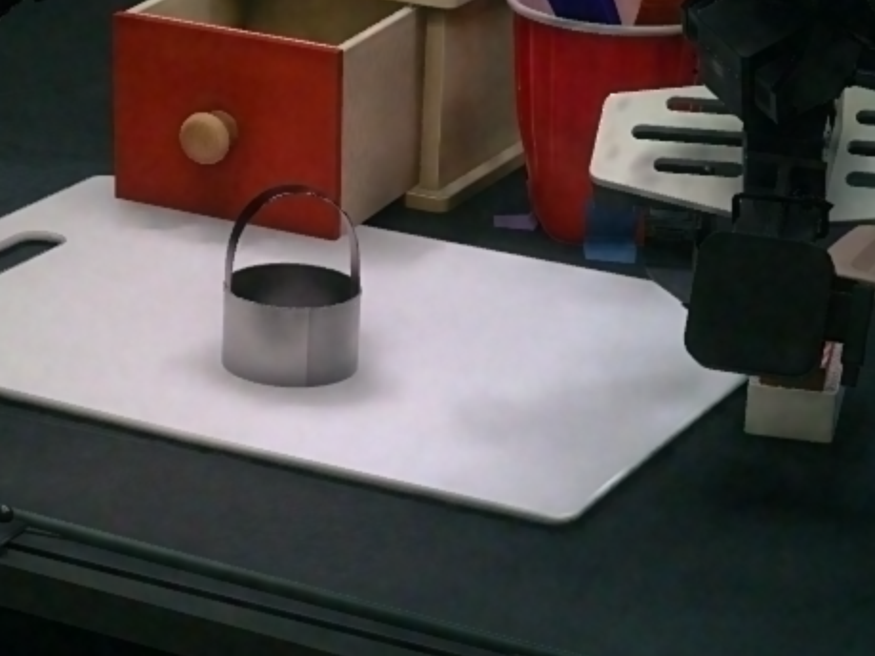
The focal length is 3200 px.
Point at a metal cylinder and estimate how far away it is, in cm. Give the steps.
Position in the image: (313, 334)
Edges: (289, 387), (295, 185)
Size in pixels = sqrt((295 - 289)^2 + (387 - 185)^2) = 202 px
Physical size: about 7.9 cm
Distance from the camera = focal length * physical size / size in pixels = 3200 * 7.9 / 202 = 125.1 cm
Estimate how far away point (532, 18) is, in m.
1.43
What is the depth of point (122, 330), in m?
1.31
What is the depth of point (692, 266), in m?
1.21
